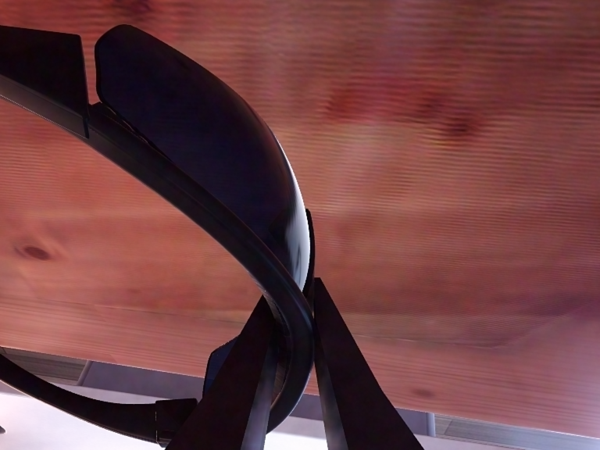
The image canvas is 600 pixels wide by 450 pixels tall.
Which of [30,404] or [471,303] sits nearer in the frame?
[471,303]

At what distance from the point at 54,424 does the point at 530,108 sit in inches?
17.64

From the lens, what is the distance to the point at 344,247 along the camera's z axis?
0.917ft

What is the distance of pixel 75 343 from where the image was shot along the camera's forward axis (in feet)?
1.271

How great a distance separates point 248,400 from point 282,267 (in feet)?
0.088

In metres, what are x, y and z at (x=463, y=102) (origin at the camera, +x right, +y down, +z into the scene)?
(0.066, -0.049, 0.212)

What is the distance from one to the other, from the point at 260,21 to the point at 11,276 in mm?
247

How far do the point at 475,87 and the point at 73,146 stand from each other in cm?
18.6

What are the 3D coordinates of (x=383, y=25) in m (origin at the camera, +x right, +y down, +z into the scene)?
(0.031, -0.074, 0.194)

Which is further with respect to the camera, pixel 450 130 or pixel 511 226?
pixel 511 226

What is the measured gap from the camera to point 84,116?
0.083 meters

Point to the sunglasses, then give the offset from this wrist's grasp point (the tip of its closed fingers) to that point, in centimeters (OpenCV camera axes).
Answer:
(152, 83), offset (-2.7, -4.4, -4.1)

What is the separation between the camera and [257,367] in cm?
11.0

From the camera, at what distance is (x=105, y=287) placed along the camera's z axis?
1.092 ft

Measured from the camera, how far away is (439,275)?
28.5 cm

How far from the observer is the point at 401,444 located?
0.311ft

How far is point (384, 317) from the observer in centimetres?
31.8
